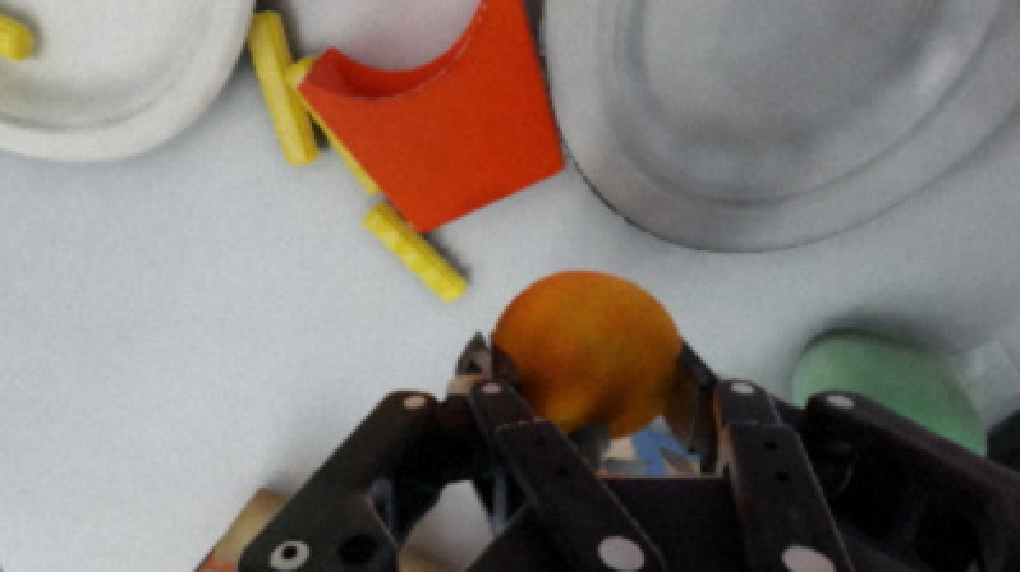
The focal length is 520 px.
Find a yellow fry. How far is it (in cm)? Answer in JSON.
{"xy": [417, 251], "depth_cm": 22.0}
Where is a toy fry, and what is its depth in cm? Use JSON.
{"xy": [274, 44], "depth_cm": 18.1}
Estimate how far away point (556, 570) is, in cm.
7.9
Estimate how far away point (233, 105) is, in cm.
20.3
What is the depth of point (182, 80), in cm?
18.0
